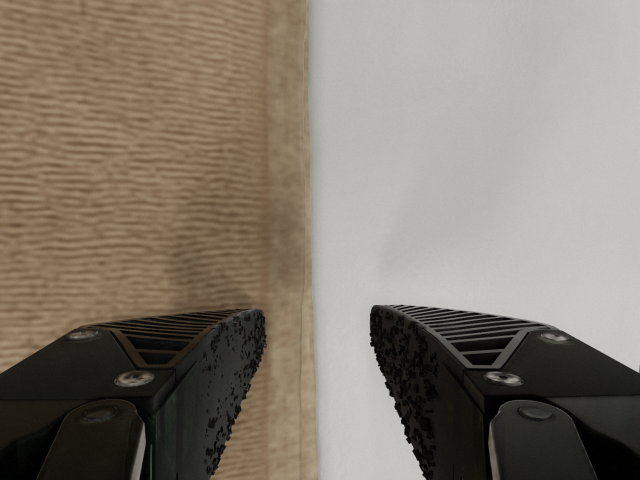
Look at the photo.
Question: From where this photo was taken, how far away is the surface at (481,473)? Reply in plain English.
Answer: The camera is 62 mm from the surface at (481,473).

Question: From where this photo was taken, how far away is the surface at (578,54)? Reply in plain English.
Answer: The camera is 186 mm from the surface at (578,54).

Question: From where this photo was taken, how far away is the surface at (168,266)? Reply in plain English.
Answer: The camera is 131 mm from the surface at (168,266).

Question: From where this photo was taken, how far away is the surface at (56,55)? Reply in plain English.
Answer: The camera is 117 mm from the surface at (56,55).

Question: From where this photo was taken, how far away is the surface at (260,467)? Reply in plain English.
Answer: The camera is 147 mm from the surface at (260,467).

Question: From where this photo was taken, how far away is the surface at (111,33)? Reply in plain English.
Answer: The camera is 121 mm from the surface at (111,33).

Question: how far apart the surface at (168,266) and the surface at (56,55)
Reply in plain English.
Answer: I'd say 59 mm.

